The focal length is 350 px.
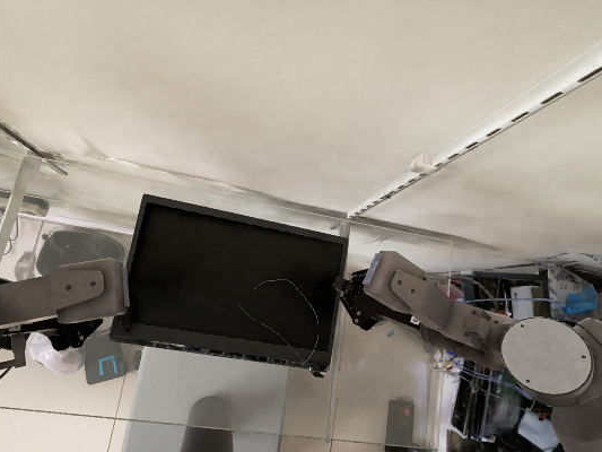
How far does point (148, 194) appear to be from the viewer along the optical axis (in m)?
0.516

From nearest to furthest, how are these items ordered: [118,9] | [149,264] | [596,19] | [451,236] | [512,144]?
[596,19]
[118,9]
[512,144]
[149,264]
[451,236]

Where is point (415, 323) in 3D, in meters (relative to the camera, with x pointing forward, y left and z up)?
(0.414, -0.134, -0.115)

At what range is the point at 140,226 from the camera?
1.724 ft

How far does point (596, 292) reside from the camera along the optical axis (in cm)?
74.4

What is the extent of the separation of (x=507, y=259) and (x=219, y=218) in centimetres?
65.0

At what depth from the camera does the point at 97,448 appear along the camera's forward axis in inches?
47.66

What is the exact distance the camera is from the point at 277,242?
1.864 feet

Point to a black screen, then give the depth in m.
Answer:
(233, 271), 0.546 m

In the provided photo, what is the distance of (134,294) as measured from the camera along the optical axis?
51.0 centimetres

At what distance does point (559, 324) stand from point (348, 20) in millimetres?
308

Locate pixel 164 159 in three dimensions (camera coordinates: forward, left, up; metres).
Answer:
(0.486, 0.192, 0.093)

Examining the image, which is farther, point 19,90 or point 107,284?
point 19,90

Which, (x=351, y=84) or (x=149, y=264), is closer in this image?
(x=351, y=84)

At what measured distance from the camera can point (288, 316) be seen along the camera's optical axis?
0.554 m

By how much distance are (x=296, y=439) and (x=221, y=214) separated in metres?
1.183

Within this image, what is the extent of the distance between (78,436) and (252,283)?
3.784ft

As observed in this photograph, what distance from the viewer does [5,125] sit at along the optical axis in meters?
0.449
